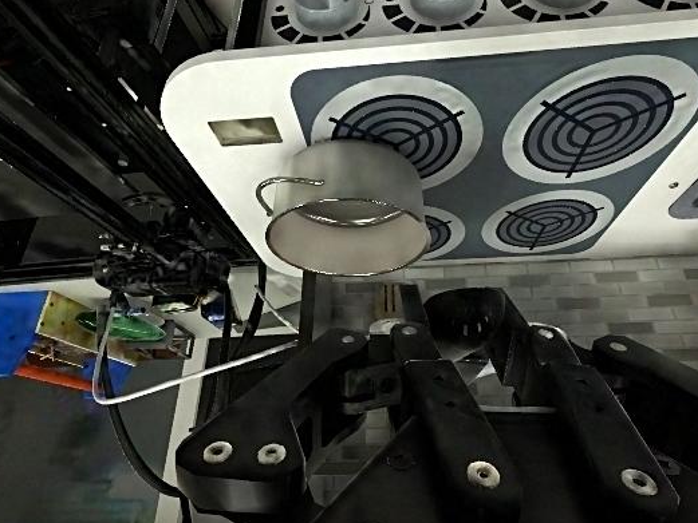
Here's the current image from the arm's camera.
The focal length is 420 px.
Where along the depth axis is the silver pot at column 366, row 185, counting from the camera? -> 26.7 cm.
How much further away from here is the point at column 160, row 147 than the point at column 691, row 387? -> 27.3 cm.
What's the distance from my viewpoint to the point at column 658, row 232? -> 39.8 cm.
Find the real distance, not the image one, between the silver pot at column 366, row 185 and the point at column 160, row 147. -> 20.7 cm.
What is the depth value of the point at column 537, row 226? -> 39.2 cm.
